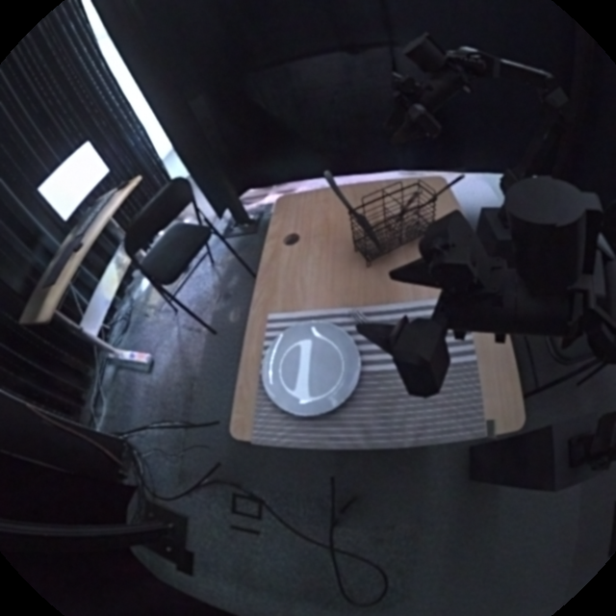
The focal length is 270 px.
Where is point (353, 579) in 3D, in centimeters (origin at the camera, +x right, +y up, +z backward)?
(17.5, -104.0, -64.9)

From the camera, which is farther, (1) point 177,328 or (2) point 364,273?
(1) point 177,328

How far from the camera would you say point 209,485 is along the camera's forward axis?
3.253ft

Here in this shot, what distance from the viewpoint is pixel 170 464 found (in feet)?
3.545

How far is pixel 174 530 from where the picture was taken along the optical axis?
86.7 centimetres

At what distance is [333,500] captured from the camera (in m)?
0.849

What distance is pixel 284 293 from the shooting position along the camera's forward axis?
669 mm

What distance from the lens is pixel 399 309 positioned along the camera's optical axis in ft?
1.838

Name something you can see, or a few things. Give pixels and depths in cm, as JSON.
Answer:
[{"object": "white round plate", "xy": [294, 372], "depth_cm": 54.4}]

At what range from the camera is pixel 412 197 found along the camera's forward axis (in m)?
0.451

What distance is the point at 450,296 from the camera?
7.75 inches

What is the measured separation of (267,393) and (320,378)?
0.116 metres

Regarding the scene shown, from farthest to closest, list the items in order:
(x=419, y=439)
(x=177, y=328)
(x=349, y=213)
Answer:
(x=177, y=328), (x=349, y=213), (x=419, y=439)

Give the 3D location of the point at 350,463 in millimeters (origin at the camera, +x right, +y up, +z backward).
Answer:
(167, -607, -929)

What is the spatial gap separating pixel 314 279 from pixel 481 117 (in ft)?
4.677

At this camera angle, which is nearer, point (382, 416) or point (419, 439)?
point (419, 439)

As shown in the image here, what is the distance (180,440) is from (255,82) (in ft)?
6.495

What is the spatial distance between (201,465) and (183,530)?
36.6 centimetres
